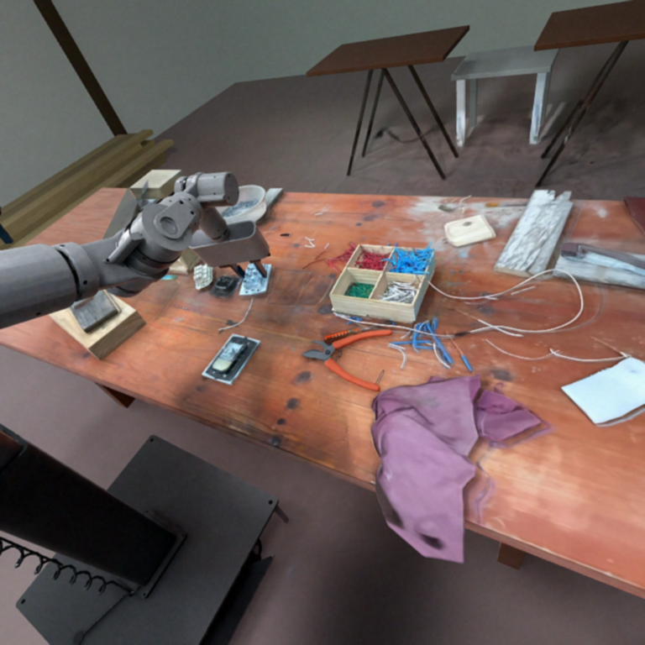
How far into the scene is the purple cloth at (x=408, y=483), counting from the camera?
583 mm.
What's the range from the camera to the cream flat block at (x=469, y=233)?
984 mm.
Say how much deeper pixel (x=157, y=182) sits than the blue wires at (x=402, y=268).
588 mm.
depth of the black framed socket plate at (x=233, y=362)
863 mm.
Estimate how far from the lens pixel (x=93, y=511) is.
897 mm.
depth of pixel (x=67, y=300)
428 mm.
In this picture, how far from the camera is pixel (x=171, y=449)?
1378 mm.
